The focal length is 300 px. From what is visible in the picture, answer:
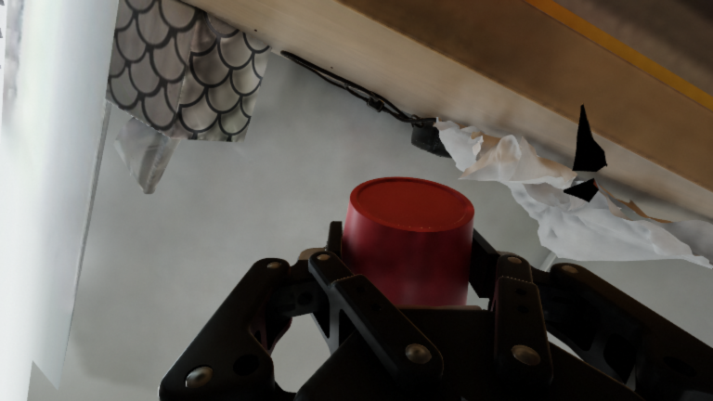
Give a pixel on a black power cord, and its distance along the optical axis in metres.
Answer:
(370, 103), 0.419 metres

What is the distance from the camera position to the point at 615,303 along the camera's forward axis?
9.6cm

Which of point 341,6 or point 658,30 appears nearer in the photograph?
point 341,6

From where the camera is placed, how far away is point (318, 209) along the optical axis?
632mm

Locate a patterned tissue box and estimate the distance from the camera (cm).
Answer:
(195, 79), 30.6 cm

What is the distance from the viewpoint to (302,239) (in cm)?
65.0

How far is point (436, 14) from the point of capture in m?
0.082

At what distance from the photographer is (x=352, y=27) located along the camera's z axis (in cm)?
9.9

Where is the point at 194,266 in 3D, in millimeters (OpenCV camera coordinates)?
(-347, 142, 633)

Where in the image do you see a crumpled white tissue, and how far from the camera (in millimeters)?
(499, 163), 166 millimeters

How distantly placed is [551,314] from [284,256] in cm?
59.6

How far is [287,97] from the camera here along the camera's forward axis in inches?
21.62

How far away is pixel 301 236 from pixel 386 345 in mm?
591

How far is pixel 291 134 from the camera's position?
57.2 cm

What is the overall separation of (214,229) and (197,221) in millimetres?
37

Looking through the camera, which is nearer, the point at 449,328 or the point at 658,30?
the point at 449,328

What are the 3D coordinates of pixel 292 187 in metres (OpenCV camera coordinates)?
(-0.130, -0.028, 0.607)

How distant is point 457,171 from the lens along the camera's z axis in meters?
0.645

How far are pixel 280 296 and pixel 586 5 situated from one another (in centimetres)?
23.8

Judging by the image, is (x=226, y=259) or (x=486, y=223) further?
(x=486, y=223)
